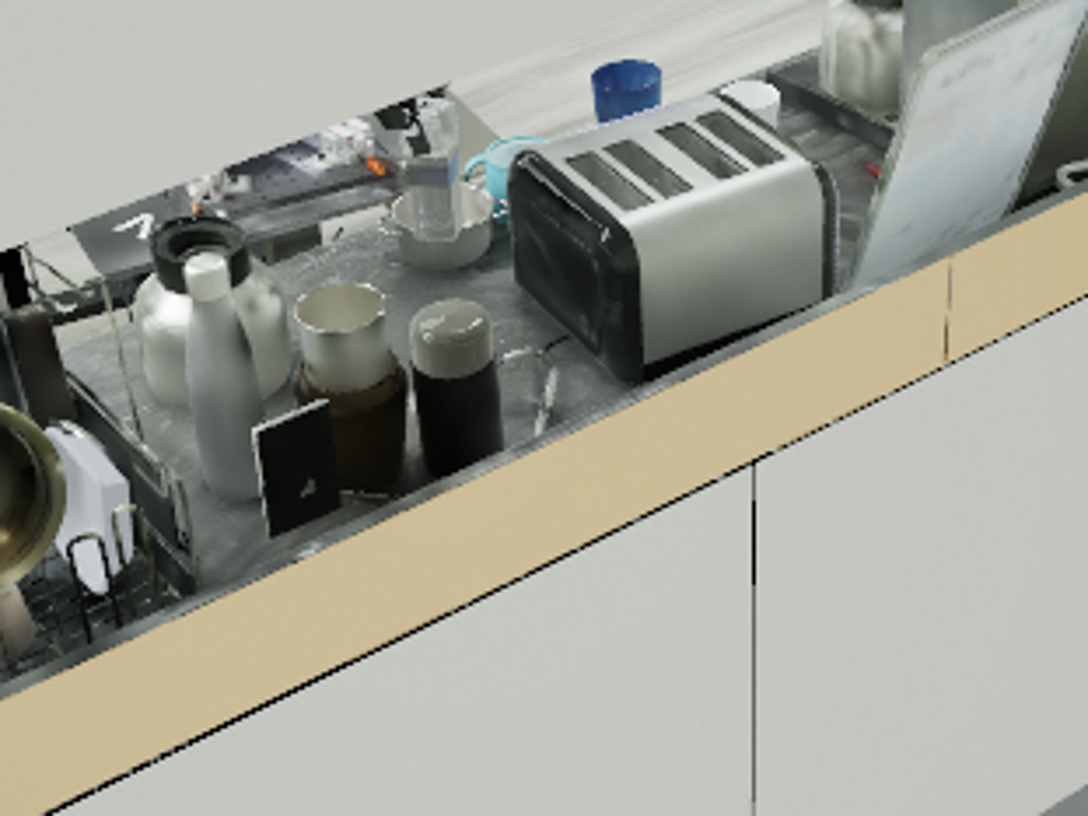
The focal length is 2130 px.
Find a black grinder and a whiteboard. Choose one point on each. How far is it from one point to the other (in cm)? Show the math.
Black grinder: pixel (463, 429), depth: about 208.3 cm
Whiteboard: pixel (946, 180), depth: about 227.2 cm
Offset across the image: about 58.1 cm
Depth offset = 227.2 - 208.3 = 18.9 cm
Straight-line distance = sqrt(offset across the image^2 + depth offset^2) = sqrt(58.1^2 + 18.9^2) = 61.1 cm
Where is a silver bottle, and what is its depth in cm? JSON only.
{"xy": [222, 383], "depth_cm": 204.9}
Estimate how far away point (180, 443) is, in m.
2.226
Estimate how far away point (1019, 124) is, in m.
2.294
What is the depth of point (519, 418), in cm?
221.0
